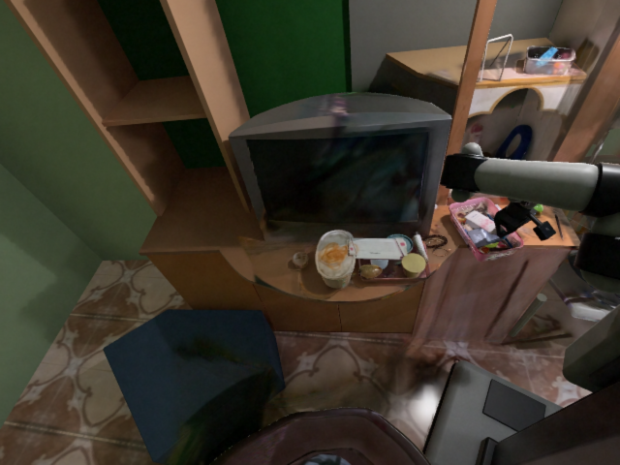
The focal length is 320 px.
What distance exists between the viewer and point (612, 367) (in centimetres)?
59.7

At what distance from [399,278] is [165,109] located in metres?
0.954

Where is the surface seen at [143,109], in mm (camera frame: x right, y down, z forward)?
(-571, -421, 1102)

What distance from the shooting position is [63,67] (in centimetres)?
94.9

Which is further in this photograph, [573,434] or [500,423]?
[500,423]

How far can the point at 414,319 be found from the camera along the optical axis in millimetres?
1551

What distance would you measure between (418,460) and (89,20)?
177.0cm

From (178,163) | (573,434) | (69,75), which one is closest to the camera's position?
(573,434)

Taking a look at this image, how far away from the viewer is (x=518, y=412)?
1256 millimetres

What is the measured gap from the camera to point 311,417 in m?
1.134

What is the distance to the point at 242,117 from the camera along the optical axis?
127.9cm

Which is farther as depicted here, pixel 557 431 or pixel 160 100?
pixel 160 100

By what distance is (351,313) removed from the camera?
155.6 cm

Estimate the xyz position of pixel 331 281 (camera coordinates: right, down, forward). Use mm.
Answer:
(68, 153, 1000)

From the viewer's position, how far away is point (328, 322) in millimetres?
1649

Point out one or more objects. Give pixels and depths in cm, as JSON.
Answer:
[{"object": "pink plastic basket", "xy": [460, 206], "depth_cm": 114.9}, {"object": "white box", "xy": [380, 244], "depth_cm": 103.9}, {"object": "white container", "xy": [338, 259], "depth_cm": 101.5}, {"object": "dark blue ring", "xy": [522, 130], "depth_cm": 120.2}]

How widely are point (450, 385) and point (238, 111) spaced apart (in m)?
1.429

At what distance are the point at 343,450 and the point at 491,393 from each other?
2.135ft
